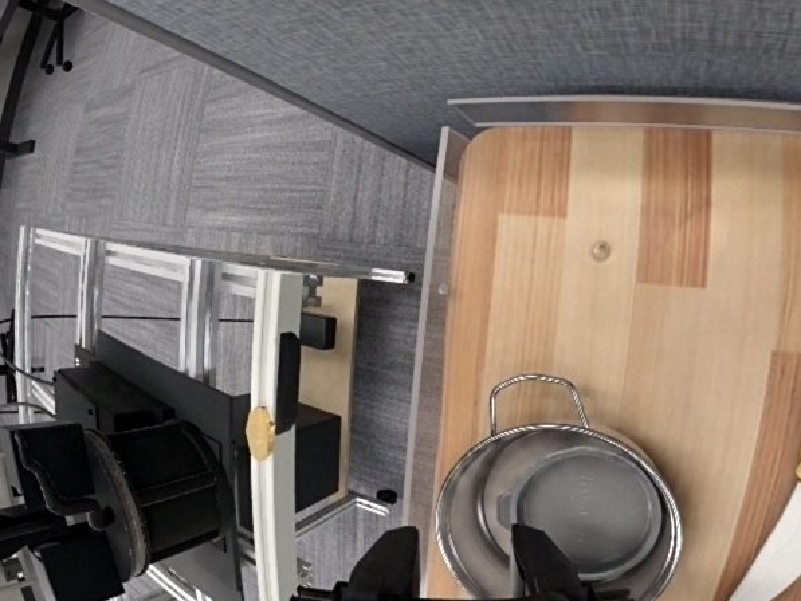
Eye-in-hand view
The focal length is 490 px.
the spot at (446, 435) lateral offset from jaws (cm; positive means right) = -0.9
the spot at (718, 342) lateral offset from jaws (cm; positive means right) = +9.9
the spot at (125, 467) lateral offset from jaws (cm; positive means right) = -18.6
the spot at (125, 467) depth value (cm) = 19.7
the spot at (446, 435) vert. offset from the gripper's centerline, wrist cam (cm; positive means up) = +2.9
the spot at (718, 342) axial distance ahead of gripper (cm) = 1.2
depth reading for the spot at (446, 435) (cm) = 21.0
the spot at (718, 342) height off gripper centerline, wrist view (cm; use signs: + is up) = +7.3
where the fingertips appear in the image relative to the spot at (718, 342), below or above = below
